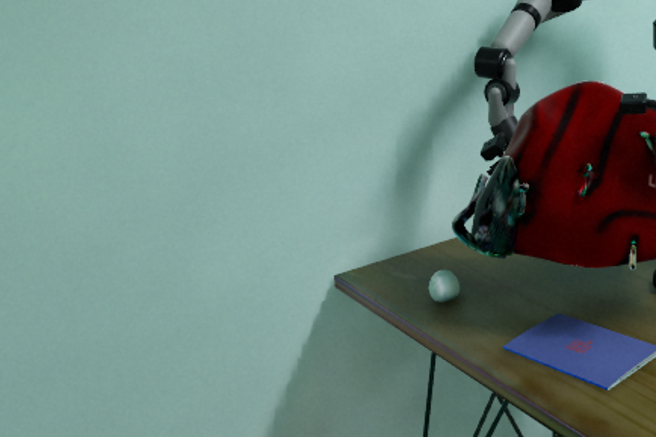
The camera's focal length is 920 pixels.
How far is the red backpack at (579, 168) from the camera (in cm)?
167.6
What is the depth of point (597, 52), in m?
2.234
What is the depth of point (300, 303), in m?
1.845
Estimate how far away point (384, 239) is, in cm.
194.3
